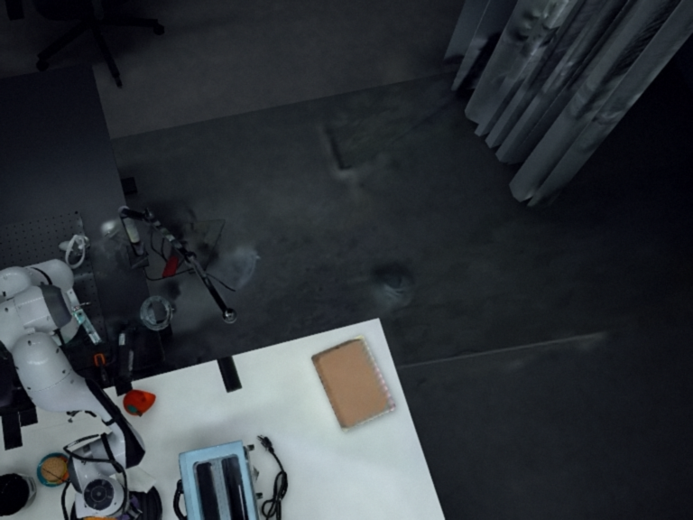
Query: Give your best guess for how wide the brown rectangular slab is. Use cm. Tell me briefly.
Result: Best guess: 19cm.
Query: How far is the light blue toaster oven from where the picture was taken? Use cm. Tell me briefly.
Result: 202cm, roughly.
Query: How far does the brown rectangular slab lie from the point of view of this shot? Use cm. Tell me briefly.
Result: Around 233cm.
